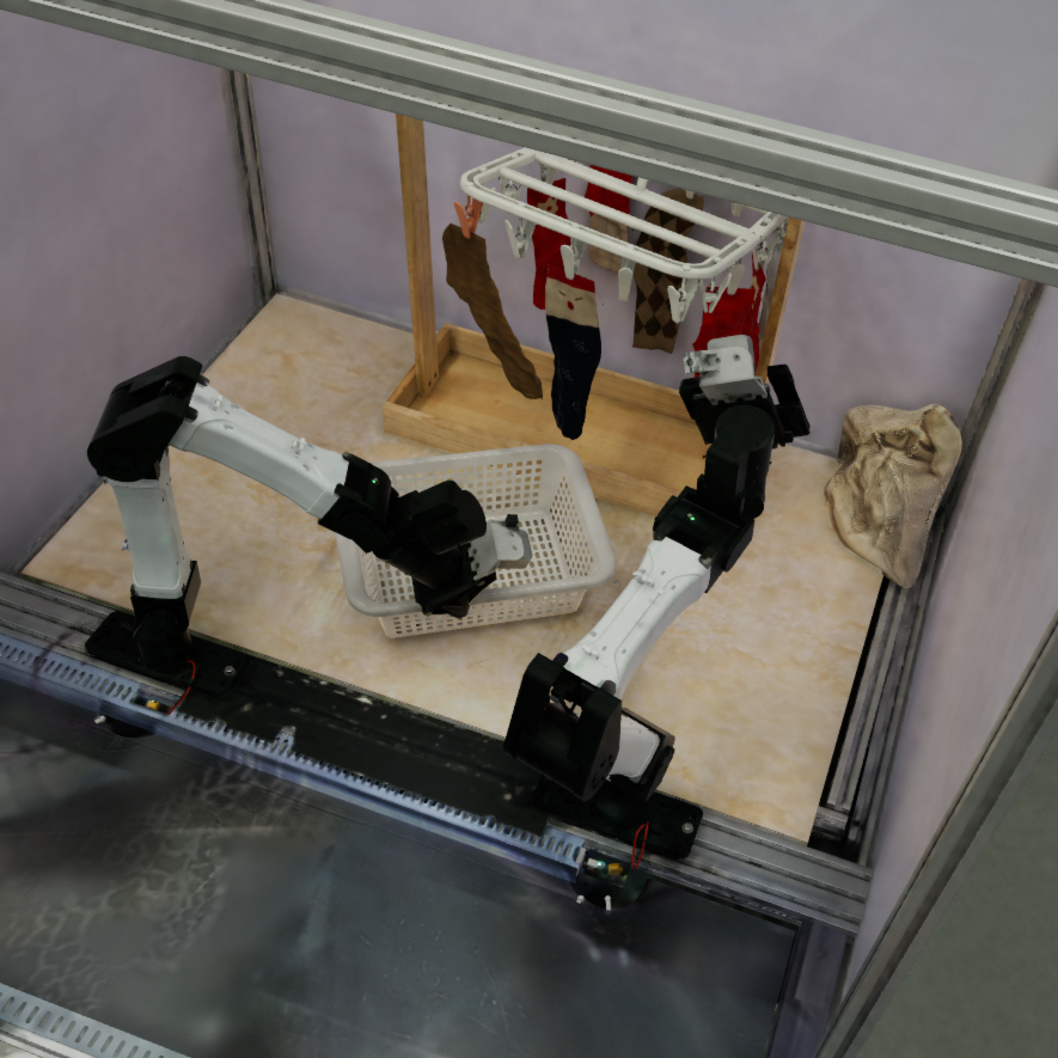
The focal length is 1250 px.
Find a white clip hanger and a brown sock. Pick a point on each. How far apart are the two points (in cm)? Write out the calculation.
White clip hanger: pixel (772, 221), depth ≈ 155.5 cm
Brown sock: pixel (464, 273), depth ≈ 156.8 cm
Difference in the image plane ≈ 39.1 cm
Depth difference = 156.8 - 155.5 = 1.3 cm
Distance = √(difference in the image plane² + depth difference²) = √(39.1² + 1.3²) = 39.1 cm
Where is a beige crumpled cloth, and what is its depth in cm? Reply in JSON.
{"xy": [906, 448], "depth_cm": 181.1}
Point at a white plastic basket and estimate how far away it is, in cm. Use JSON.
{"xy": [603, 554], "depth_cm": 164.4}
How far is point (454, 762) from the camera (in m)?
1.534
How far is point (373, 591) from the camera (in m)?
1.649
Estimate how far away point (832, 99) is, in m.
1.615
